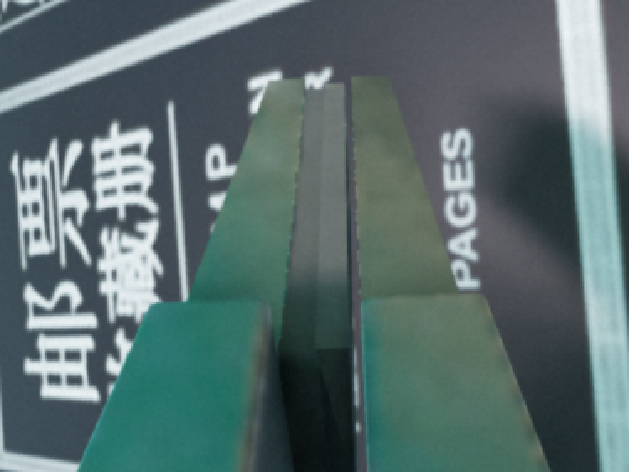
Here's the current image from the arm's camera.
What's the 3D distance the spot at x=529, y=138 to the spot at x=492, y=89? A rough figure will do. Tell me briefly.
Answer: Roughly 0.01 m in a straight line.
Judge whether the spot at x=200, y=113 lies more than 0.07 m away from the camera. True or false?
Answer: True.
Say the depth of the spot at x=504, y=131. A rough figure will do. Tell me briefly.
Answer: Somewhere near 0.12 m.
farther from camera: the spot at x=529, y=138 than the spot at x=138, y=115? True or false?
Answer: False.
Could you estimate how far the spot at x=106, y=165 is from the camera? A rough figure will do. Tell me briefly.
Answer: 0.19 m or so.
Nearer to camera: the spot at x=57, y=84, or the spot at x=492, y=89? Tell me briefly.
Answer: the spot at x=492, y=89
